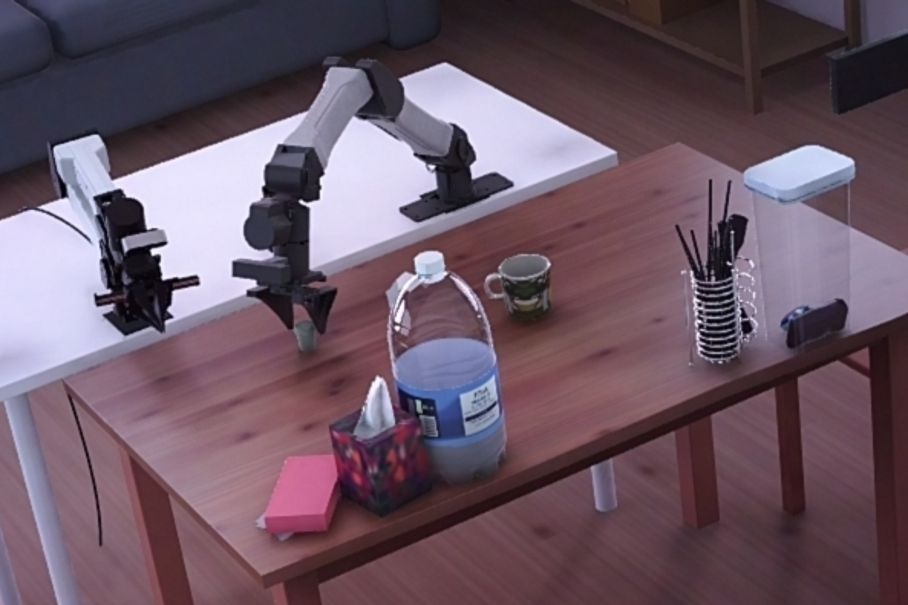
> How long is the large clear water bottle at <435, 374> from one end to the other (meters)? Tell me briefly.
It's 0.31m long.
> Is the clear storage container at <813, 281>'s width bigger than 0.08m? Answer yes or no.
yes
> Is the patterned coffee cup at <516, 274> nearer to the camera than the reddish-brown wooden chair at <792, 467>, or the other way round? Tell me briefly.
The patterned coffee cup, I think.
> What's the actual width of the large clear water bottle at <435, 374> (meters)? Tell me briefly.
About 0.14m, judging by the image.
